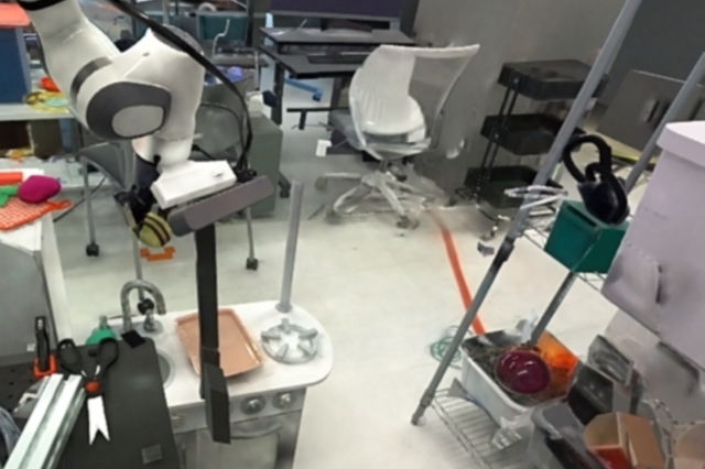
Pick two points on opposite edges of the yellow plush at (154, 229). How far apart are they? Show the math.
True size ≈ 6.0 cm
Opposite edges: (139, 241), (166, 222)
Apparent size = √((166 − 139)² + (241 − 222)²) = 33 px
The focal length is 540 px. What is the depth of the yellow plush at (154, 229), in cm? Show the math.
Depth = focal length × true size / apparent size = 540 × 6.0 / 33 = 98.2 cm
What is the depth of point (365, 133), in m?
2.474
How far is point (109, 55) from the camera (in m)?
0.676
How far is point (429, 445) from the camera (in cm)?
163.2
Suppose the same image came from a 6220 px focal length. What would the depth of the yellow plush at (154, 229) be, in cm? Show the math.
Depth = focal length × true size / apparent size = 6220 × 6.0 / 33 = 1130.9 cm
